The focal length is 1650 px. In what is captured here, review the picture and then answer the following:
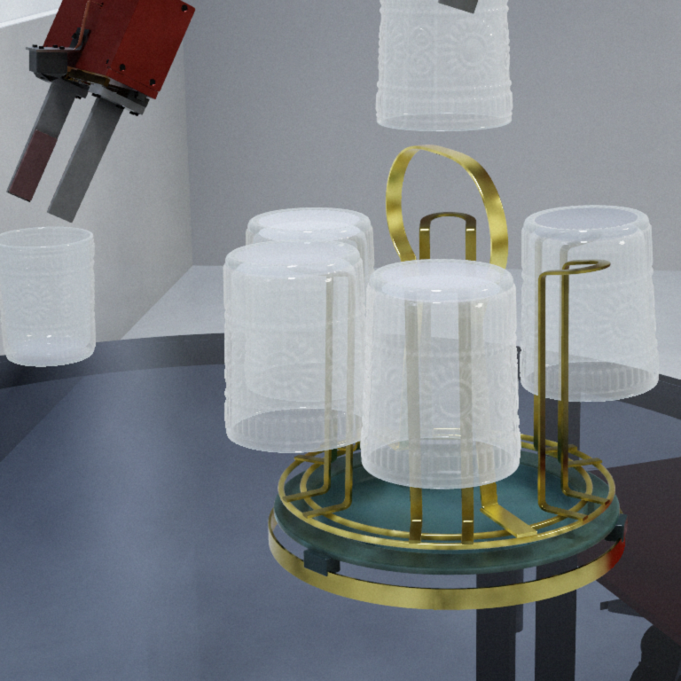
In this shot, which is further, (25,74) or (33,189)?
(25,74)

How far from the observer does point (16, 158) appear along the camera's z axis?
2.418m

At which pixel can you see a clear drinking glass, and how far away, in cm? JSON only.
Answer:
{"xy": [448, 395], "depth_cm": 77.0}

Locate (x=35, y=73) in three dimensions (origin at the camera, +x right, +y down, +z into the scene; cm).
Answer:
(-23.1, -20.3, 125.1)

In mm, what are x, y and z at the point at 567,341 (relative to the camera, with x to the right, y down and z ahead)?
(121, 1, 875)

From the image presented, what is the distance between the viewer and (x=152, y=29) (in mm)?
1196

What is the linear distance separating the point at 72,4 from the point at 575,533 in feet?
2.156

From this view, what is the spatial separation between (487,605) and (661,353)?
2.074 meters

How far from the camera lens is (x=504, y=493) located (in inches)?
37.90

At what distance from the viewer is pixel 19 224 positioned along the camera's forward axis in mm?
2435

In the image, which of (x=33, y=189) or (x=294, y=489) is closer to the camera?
(x=294, y=489)

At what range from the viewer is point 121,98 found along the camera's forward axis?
120.3cm

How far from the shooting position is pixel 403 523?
0.920 meters

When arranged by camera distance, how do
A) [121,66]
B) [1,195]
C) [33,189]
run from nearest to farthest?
[121,66]
[33,189]
[1,195]

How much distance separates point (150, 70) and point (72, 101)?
0.137 m

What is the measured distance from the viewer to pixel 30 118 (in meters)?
2.479

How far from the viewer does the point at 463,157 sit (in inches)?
33.29

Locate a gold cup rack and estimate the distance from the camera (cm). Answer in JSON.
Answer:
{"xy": [457, 528], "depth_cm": 91.2}

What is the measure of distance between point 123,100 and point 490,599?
1.753ft
